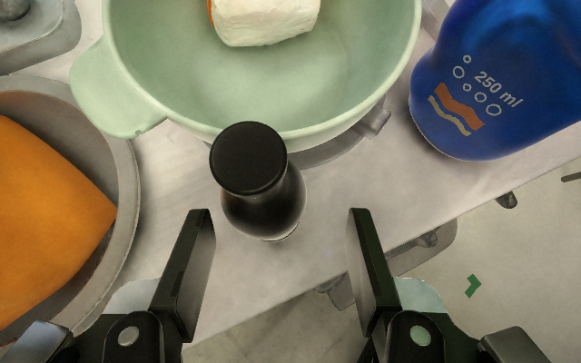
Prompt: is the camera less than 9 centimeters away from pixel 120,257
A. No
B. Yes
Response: A.

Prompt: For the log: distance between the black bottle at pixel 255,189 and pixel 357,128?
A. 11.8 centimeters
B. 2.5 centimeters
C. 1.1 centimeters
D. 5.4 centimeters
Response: A.

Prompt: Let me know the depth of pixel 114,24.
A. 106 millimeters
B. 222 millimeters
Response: A.

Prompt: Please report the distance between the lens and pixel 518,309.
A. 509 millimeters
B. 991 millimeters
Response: B.

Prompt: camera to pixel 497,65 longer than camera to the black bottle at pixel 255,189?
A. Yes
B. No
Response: A.

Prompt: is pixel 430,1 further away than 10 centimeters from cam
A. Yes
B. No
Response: A.

